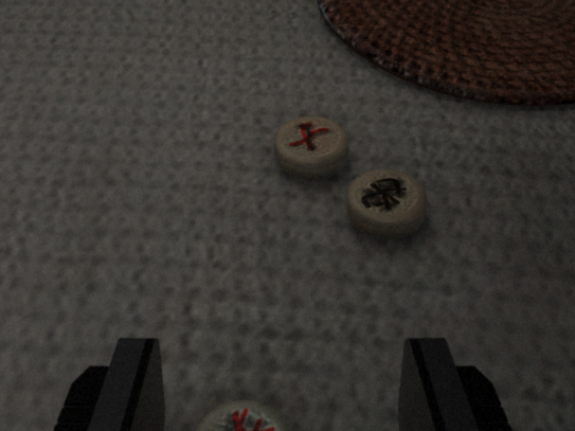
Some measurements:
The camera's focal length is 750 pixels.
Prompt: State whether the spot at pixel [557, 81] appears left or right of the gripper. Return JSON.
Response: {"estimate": "right"}

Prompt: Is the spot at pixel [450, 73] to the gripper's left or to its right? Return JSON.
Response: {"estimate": "right"}

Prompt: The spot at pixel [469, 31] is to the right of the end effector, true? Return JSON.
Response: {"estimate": true}

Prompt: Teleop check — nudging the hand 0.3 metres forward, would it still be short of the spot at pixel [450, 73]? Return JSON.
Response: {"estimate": false}

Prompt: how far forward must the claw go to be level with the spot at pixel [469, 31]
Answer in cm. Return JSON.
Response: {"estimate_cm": 20.5}

